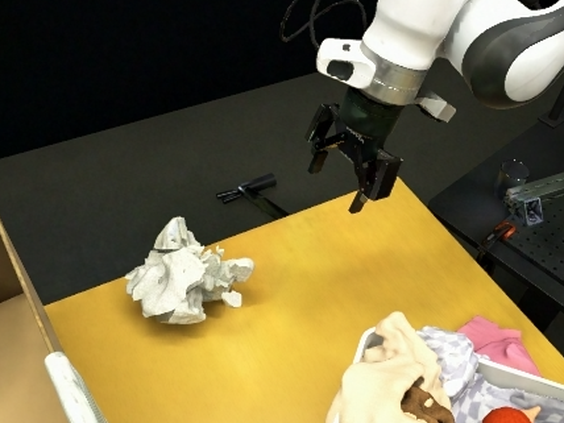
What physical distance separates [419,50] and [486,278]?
22.28 inches

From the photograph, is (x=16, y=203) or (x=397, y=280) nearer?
(x=397, y=280)

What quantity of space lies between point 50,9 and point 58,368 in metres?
1.74

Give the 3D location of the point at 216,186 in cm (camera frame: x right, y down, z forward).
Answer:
(-25.6, -9.7, 223.9)

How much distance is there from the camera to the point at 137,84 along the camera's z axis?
7.807 ft

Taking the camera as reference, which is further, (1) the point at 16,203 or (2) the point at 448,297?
(1) the point at 16,203

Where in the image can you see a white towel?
[177, 290]

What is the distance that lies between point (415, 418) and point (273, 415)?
0.852ft

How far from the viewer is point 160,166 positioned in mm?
2307

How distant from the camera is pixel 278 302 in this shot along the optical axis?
100.7 centimetres

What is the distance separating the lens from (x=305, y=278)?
104.5 cm

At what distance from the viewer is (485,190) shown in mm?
1213

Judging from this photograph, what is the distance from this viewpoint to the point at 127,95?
2.39m

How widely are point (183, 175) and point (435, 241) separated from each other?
4.491ft

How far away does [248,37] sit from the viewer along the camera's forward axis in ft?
8.13

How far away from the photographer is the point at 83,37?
2.15m

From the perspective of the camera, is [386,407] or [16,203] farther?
[16,203]

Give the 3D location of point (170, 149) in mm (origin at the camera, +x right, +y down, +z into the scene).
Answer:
(-461, -255, 2379)
